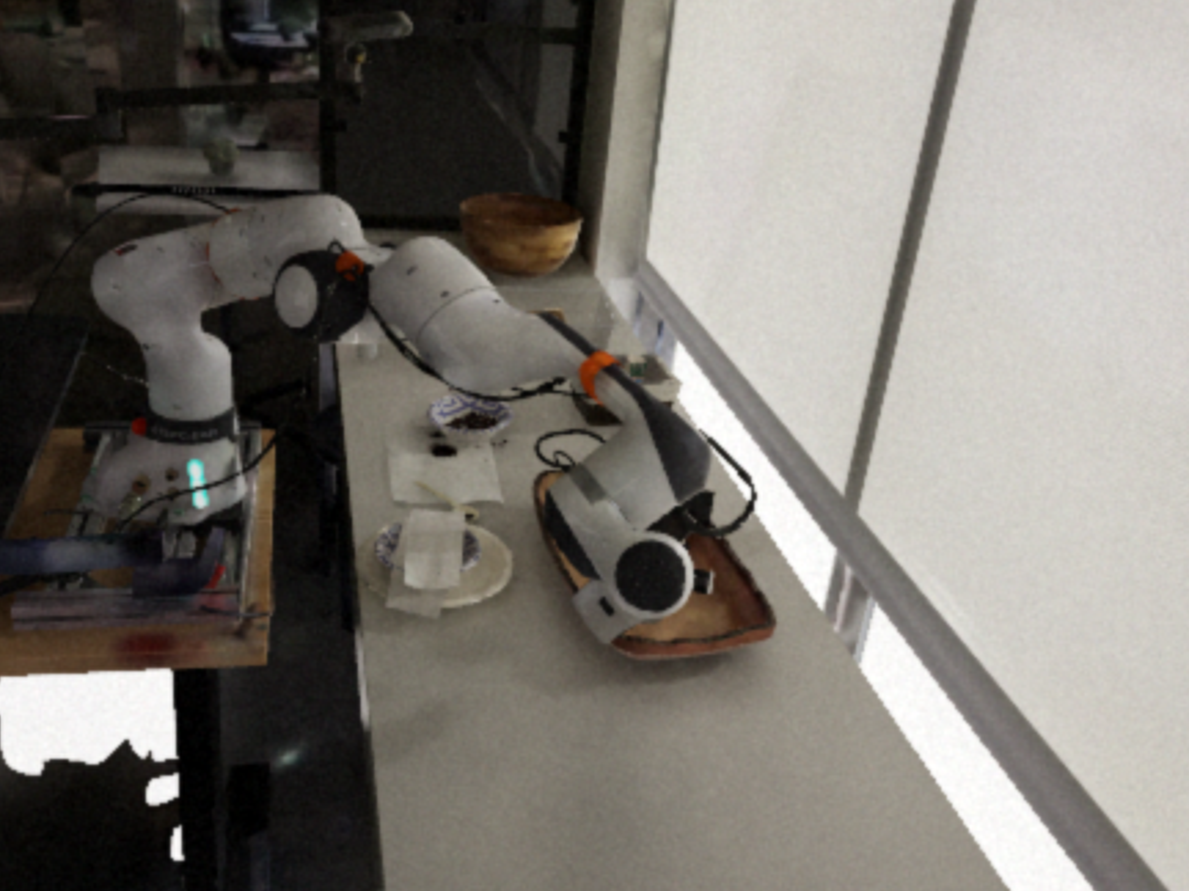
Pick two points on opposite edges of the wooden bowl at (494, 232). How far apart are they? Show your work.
Actual span ≈ 27.5 cm
Edges: (462, 235), (577, 235)
Span in the image = 577 - 462 = 115 px
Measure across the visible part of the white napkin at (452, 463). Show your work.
Actual span ≈ 17.7 cm
Edges: (388, 463), (494, 463)
Span in the image = 494 - 388 = 106 px
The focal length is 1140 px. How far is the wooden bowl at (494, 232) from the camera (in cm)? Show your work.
Depth = focal length · actual span / span in the image = 1140 · 27.5 / 115 = 272.6 cm
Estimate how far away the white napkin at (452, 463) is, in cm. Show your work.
Depth = focal length · actual span / span in the image = 1140 · 17.7 / 106 = 190.4 cm
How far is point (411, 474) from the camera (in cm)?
187.7
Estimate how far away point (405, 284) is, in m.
1.226
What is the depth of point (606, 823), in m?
1.240
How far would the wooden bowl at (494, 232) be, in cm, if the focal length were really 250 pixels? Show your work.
Depth = focal length · actual span / span in the image = 250 · 27.5 / 115 = 59.8 cm
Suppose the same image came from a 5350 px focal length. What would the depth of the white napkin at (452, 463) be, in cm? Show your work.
Depth = focal length · actual span / span in the image = 5350 · 17.7 / 106 = 893.3 cm
